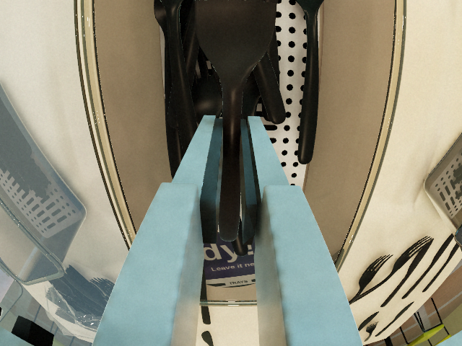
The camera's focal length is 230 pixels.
1. In 3D, how far are the fingertips from the black fork @ (397, 264) in centimeters? Round it. Format: JSON
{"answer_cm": 27}
2. whats the distance gripper tips -> the black utensil @ (304, 131)
Answer in centimeters. Round it. Format: JSON
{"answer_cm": 6}
3. from the fingertips, is the black knife @ (420, 254) under 18cm away
Format: JSON
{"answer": false}
